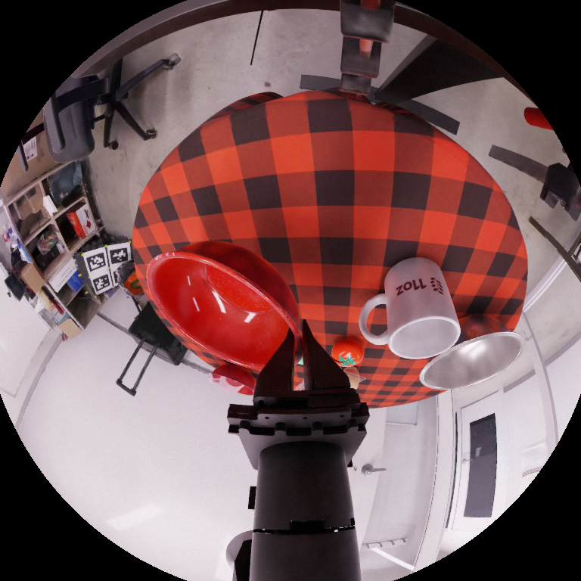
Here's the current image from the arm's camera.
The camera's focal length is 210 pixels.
Along the tool axis, the red tomato near x=345, y=350 sits beyond the tool tip by 120 mm.
Measured against the claw, the red tomato near x=345, y=350 lies right.
I need to move sideways to line up with the steel bowl near x=478, y=352, and the move is 363 mm to the right.
Along the gripper's pointing direction, the steel bowl near x=478, y=352 lies ahead of the fingertips by 57 mm.
In the gripper's own frame, the red tomato near x=345, y=350's up/down displacement from the approach line is 134 mm down.
